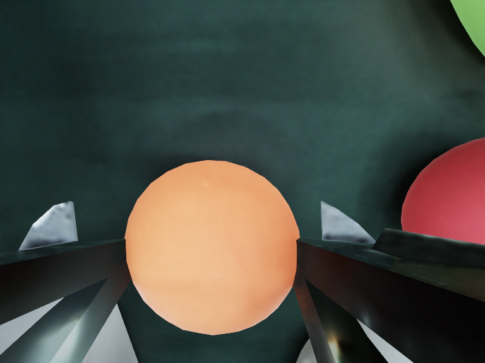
Q1. Is pixel (417, 224) within 4 centimetres of the gripper's line of approach?
A1. Nope

Q2. Is pixel (472, 28) within 5 centimetres of the gripper's line of approach?
A2. Nope

Q3. Is pixel (113, 311) within 3 centimetres of the gripper's line of approach?
A3. Nope

Q4. How far forward until the jaws are level with pixel (113, 311)? A rough figure will do. Tell me briefly.
A4. Approx. 3 centimetres.

